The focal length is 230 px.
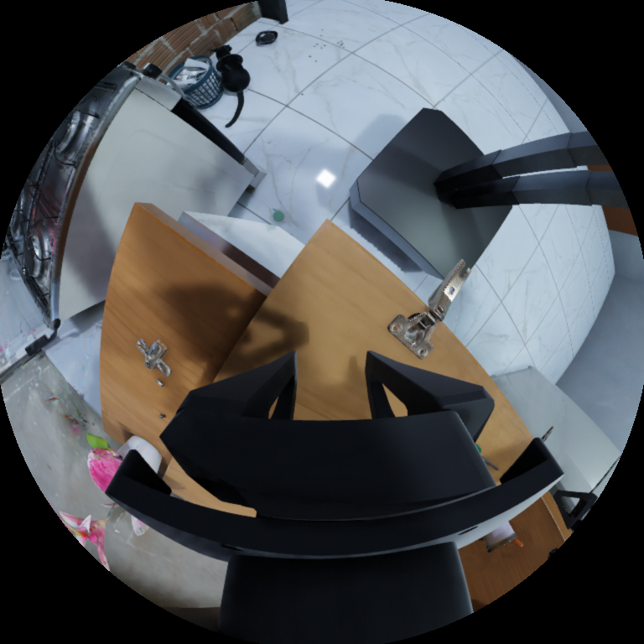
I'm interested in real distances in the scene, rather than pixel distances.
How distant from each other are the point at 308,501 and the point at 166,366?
0.22 metres

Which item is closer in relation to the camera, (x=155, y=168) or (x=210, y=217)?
(x=210, y=217)

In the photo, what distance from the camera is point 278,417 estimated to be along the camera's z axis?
9.8 centimetres

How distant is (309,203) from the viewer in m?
0.94

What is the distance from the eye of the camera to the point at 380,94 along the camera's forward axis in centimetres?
70.4

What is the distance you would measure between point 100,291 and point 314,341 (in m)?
0.58

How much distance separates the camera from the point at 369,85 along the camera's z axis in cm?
68.4

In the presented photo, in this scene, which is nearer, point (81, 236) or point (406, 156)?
point (81, 236)

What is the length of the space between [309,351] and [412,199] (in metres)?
0.81

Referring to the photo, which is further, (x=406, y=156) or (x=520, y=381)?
(x=520, y=381)

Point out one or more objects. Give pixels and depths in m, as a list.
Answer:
- loose silver mounting plate [156, 356]: 0.177 m
- oven door [199, 120]: 0.303 m
- metal hinge [423, 329]: 0.161 m

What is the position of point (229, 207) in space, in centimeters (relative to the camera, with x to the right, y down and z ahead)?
(-39.1, -48.3, 81.4)

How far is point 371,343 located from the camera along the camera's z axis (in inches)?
6.38

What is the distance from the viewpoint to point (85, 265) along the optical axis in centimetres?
27.3

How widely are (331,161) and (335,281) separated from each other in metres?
1.02

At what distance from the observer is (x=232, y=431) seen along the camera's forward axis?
1.62 inches

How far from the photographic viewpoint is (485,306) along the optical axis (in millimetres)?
1144

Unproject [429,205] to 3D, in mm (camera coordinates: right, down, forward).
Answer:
(415, -451, 722)
